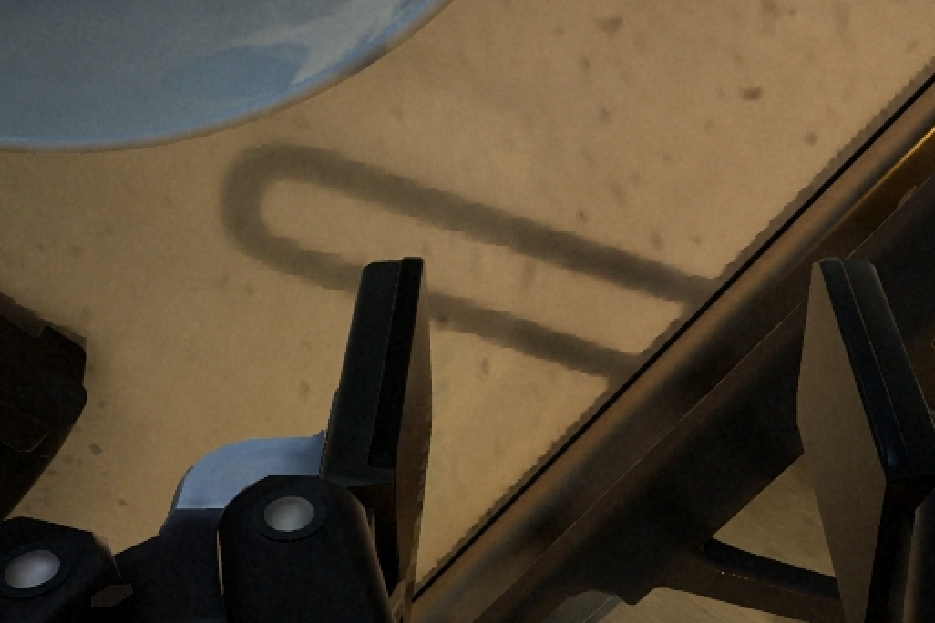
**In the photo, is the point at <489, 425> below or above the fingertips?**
Below

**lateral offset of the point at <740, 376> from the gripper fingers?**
1.4 inches right

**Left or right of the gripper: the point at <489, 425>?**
Left

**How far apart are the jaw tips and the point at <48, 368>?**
8.9 inches

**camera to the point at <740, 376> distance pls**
12.6 inches

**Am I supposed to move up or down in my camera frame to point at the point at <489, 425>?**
Down

